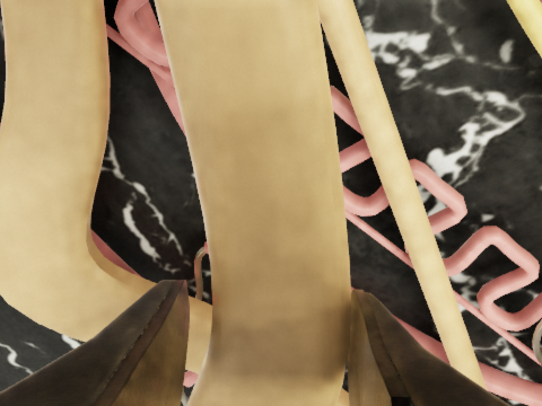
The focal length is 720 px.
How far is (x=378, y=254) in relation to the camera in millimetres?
272

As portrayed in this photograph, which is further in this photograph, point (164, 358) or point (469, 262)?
point (469, 262)

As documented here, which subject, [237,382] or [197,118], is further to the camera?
[237,382]

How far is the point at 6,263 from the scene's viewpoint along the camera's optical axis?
0.781ft

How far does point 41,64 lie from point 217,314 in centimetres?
9.6

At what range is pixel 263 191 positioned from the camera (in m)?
0.121

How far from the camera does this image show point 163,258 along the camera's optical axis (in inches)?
10.90

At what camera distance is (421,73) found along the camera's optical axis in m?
0.228

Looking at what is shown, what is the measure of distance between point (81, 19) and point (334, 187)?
0.100m

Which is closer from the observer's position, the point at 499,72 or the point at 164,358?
the point at 164,358

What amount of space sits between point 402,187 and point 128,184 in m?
0.099

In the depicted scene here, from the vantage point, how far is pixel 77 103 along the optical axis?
0.202 m

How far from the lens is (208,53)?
0.107 meters

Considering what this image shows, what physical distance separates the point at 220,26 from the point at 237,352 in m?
0.069

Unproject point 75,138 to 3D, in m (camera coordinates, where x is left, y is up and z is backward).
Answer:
(0.056, 0.019, -0.209)

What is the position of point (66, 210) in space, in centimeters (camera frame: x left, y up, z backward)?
(6.3, -0.2, -22.5)

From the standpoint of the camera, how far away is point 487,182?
0.251 m
